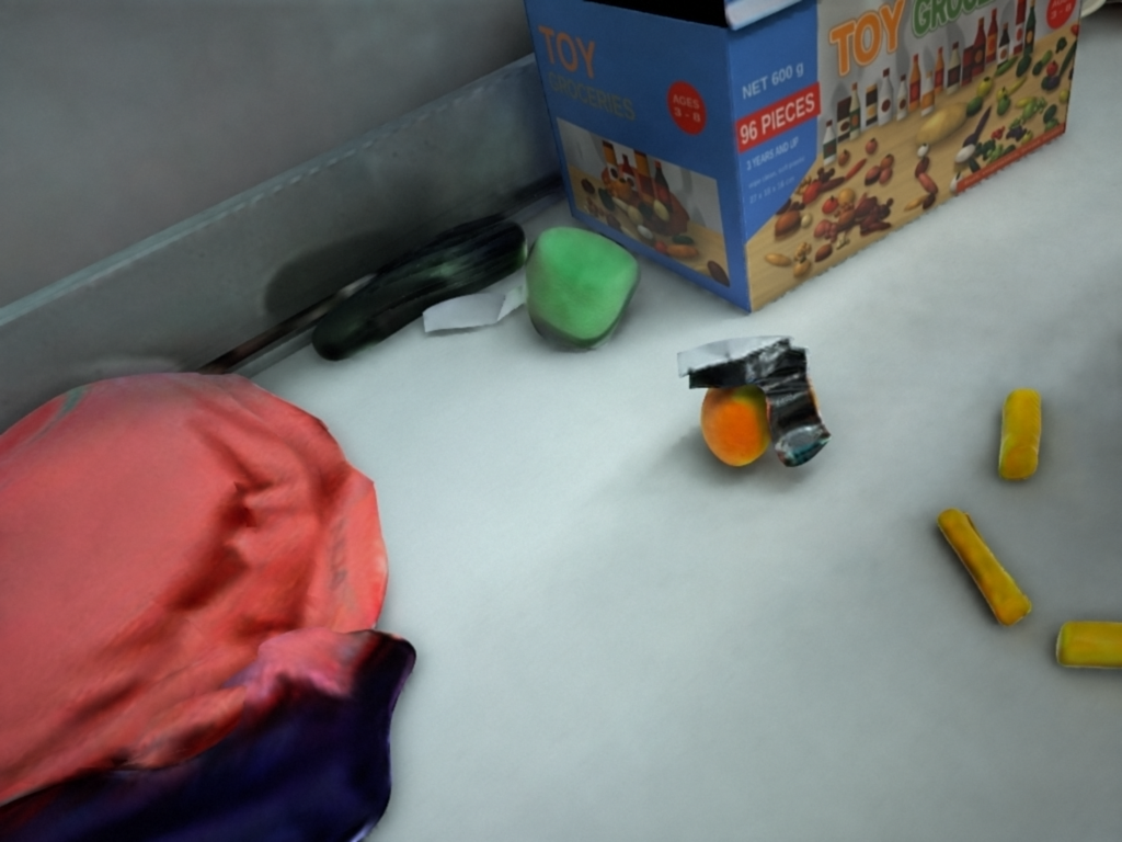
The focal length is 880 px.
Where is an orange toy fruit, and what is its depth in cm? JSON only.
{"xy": [741, 391], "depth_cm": 40.2}
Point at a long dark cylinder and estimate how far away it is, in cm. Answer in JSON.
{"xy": [472, 259], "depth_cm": 61.1}
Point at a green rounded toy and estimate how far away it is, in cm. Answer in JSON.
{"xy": [595, 270], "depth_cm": 50.0}
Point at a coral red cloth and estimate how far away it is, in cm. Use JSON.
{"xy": [206, 473], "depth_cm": 46.5}
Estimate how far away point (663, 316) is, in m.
0.534
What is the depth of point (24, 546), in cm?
41.4
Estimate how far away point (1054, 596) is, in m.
0.335
